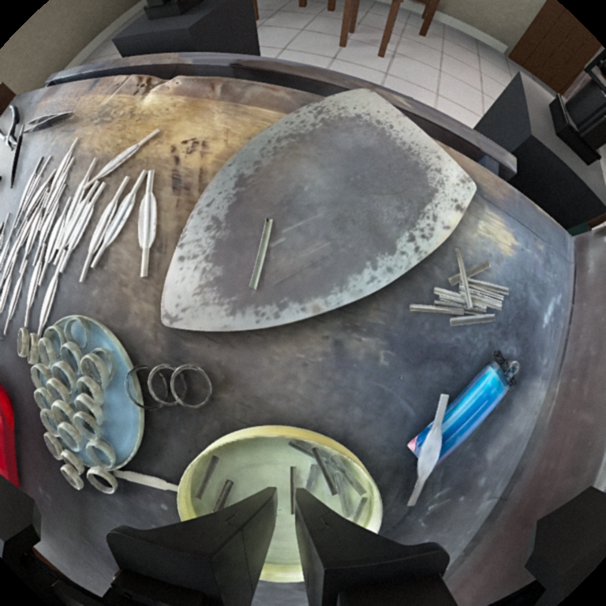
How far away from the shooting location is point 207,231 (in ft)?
0.414

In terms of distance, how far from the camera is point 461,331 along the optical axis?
132 mm

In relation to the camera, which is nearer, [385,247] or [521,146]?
[385,247]

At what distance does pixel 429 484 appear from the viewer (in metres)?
0.123

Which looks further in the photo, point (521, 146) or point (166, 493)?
point (521, 146)

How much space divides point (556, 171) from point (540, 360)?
20.3 cm

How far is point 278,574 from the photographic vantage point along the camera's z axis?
4.13 inches

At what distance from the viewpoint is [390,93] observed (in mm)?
169

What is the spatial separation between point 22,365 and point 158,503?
0.149 metres

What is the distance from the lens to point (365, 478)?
0.121 metres

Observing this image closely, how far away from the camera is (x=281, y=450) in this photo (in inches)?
4.82

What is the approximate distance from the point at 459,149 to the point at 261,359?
22.3 cm

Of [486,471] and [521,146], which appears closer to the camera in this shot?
[486,471]

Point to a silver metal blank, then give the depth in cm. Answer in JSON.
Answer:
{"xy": [66, 237], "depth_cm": 13.4}

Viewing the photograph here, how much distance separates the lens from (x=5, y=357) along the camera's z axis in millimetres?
126

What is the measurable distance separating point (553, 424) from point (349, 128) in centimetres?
22.6

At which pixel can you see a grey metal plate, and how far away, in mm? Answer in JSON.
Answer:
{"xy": [360, 185], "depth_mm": 129}

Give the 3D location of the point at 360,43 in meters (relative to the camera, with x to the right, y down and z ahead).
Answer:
(0.352, -1.580, 1.091)

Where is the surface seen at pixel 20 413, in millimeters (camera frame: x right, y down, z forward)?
(-232, 91, 122)
